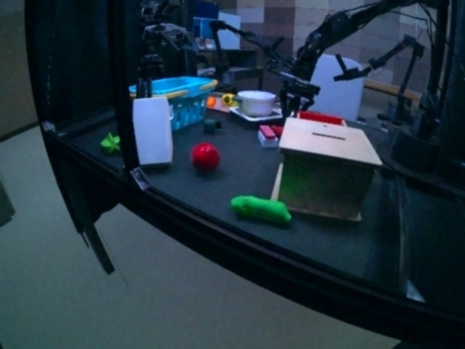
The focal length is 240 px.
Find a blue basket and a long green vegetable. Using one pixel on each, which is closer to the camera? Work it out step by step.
Blue basket: at (199, 87), depth ~ 61.5 cm
Long green vegetable: at (248, 205), depth ~ 33.7 cm
Comparison: 33.7 < 61.5
Closer to the camera: long green vegetable
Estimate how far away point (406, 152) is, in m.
0.441
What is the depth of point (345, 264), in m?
0.269
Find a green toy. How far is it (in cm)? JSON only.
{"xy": [111, 146], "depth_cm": 50.6}
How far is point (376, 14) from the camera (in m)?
0.384
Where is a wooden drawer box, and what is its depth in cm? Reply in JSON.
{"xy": [340, 173], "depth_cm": 30.8}
